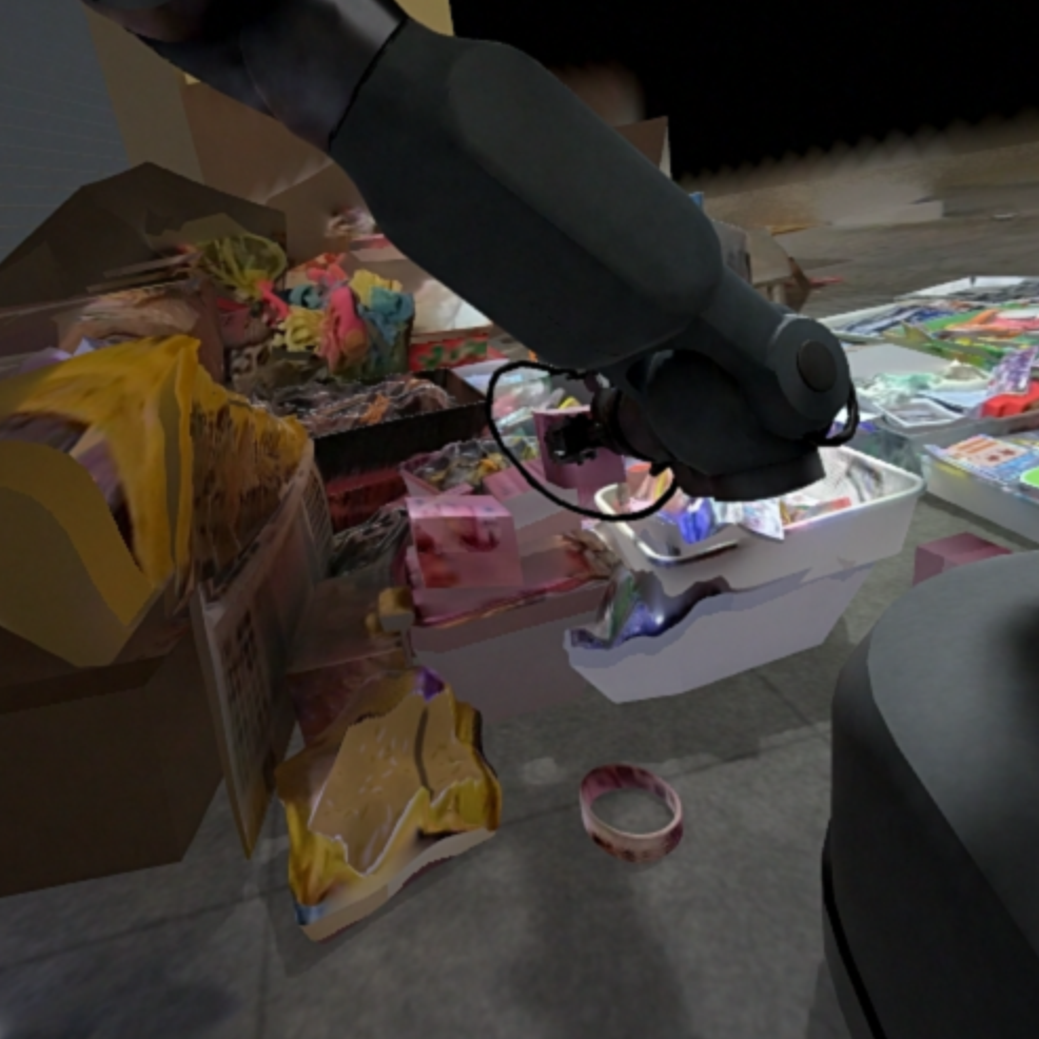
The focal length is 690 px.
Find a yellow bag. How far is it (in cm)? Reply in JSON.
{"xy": [401, 730], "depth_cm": 60.9}
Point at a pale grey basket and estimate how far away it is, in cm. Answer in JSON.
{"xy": [631, 667], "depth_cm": 65.0}
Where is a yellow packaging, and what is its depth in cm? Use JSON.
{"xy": [140, 485], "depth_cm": 46.9}
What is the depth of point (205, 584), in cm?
49.5
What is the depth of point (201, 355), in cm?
100.3
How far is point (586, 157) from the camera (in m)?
0.301
